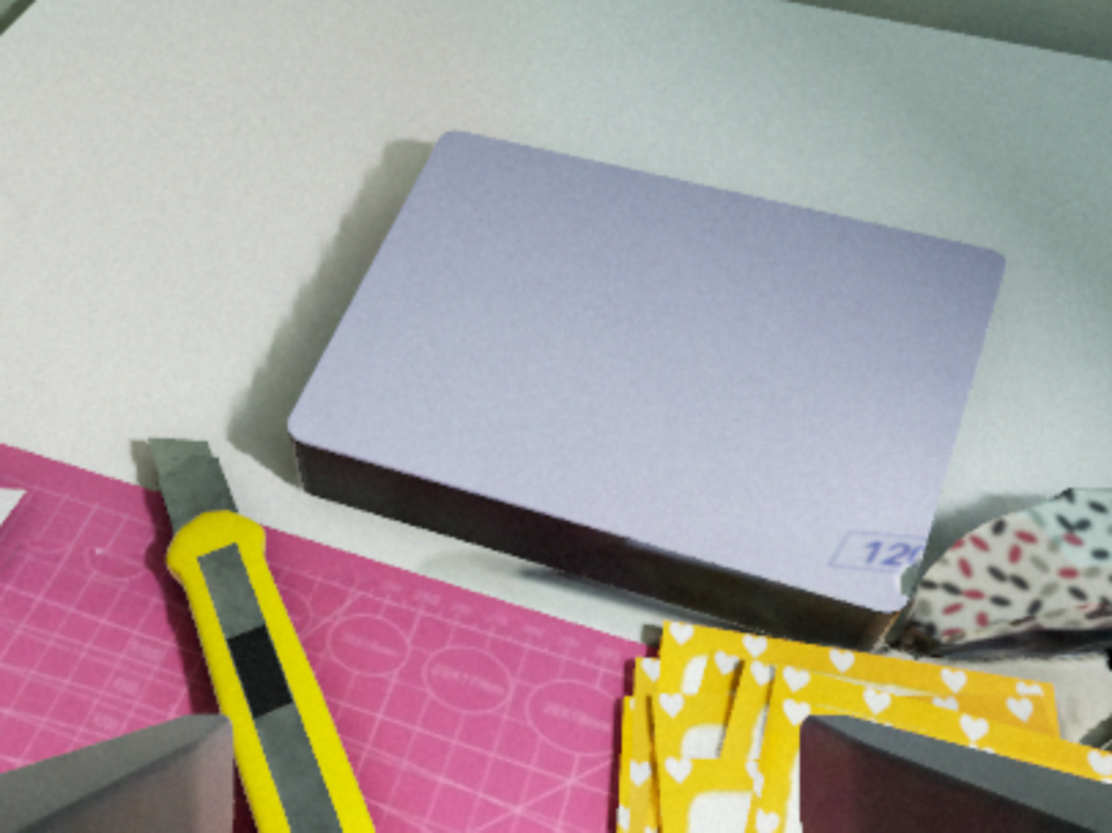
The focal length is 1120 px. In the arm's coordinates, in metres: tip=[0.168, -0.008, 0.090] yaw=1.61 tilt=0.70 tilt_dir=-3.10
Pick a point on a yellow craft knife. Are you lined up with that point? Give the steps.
Yellow craft knife: at (283, 738)
Spot straight below the gripper: below the image
Offset right in the image ≈ -0.048 m
Offset up in the image ≈ 0.061 m
Image right, in the arm's axes = (cos(yaw), sin(yaw)) = (cos(1.61), sin(1.61)) = (-0.039, 0.999)
Image up, in the arm's axes = (-sin(yaw), cos(yaw)) = (-0.999, -0.039)
Move = offset right * image right + offset up * image up = -0.048 * (-0.039, 0.999) + 0.061 * (-0.999, -0.039) = (-0.059, -0.050) m
New position = tip + move = (0.168, -0.008) + (-0.059, -0.050) = (0.109, -0.058) m
Length of the move = sqrt((-0.059)^2 + (-0.050)^2) = 0.077 m
Lined up (within 0.02 m)? 0.077 >= 0.02, so no
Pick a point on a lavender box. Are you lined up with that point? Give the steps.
Lavender box: at (771, 606)
Spot straight below the gripper: below the image
Offset right in the image ≈ 0.075 m
Offset up in the image ≈ 0.095 m
Image right, in the arm's axes = (cos(yaw), sin(yaw)) = (cos(1.61), sin(1.61)) = (-0.039, 0.999)
Image up, in the arm's axes = (-sin(yaw), cos(yaw)) = (-0.999, -0.039)
Move = offset right * image right + offset up * image up = 0.075 * (-0.039, 0.999) + 0.095 * (-0.999, -0.039) = (-0.098, 0.071) m
New position = tip + move = (0.168, -0.008) + (-0.098, 0.071) = (0.070, 0.063) m
Length of the move = sqrt((-0.098)^2 + 0.071^2) = 0.121 m
Lined up (within 0.02 m)? 0.121 >= 0.02, so no
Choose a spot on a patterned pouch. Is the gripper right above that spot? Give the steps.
Patterned pouch: at (1094, 552)
Spot straight below the gripper: below the image
Offset right in the image ≈ 0.151 m
Offset up in the image ≈ 0.100 m
Image right, in the arm's axes = (cos(yaw), sin(yaw)) = (cos(1.61), sin(1.61)) = (-0.039, 0.999)
Image up, in the arm's axes = (-sin(yaw), cos(yaw)) = (-0.999, -0.039)
Move = offset right * image right + offset up * image up = 0.151 * (-0.039, 0.999) + 0.100 * (-0.999, -0.039) = (-0.106, 0.147) m
New position = tip + move = (0.168, -0.008) + (-0.106, 0.147) = (0.062, 0.139) m
Length of the move = sqrt((-0.106)^2 + 0.147^2) = 0.181 m
Lined up (within 0.02 m)? 0.181 >= 0.02, so no
